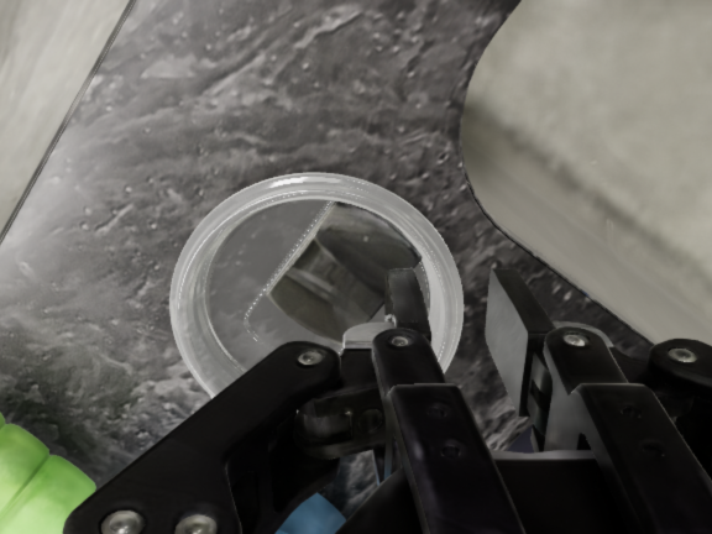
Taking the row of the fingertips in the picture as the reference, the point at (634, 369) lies below it.
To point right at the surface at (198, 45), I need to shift 6.9 centimeters left and 6.5 centimeters up.
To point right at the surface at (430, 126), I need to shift 0.3 centimeters left and 4.3 centimeters up.
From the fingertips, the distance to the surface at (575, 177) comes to 19.7 centimeters.
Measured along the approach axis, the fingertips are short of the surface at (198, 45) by 3.0 centimeters.
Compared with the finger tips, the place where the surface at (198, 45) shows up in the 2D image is higher.
